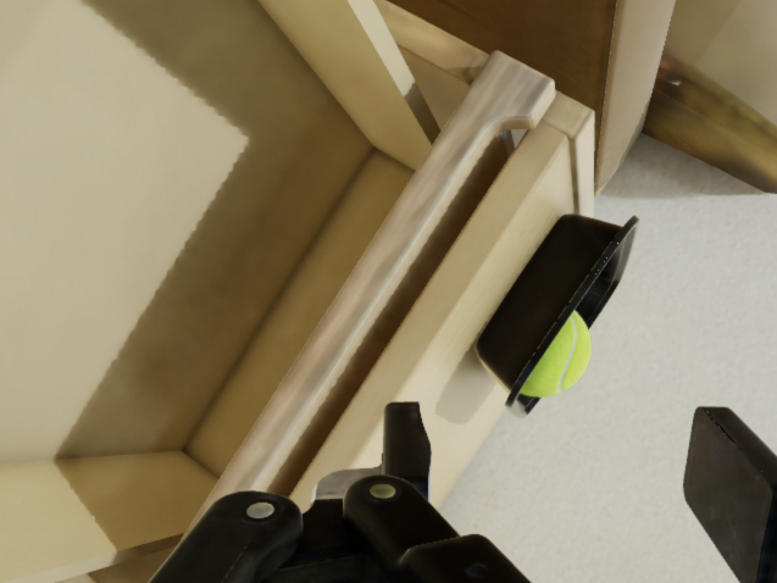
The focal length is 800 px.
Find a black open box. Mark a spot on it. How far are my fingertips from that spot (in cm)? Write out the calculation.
Where the fingertips would meet: pixel (548, 433), depth ~ 17.3 cm
Black open box: pixel (544, 288), depth ~ 50.4 cm
Ahead = object depth - fingertip depth = 50.4 - 17.3 = 33.1 cm
Right of the fingertips ~ 6.7 cm
Down from the fingertips ~ -6.3 cm
Distance = sqrt(ahead**2 + right**2 + down**2) = sqrt(33.1**2 + 6.7**2 + (-6.3)**2) = 34.4 cm
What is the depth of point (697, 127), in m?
0.841
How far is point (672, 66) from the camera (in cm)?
77.1
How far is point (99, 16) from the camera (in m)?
0.350
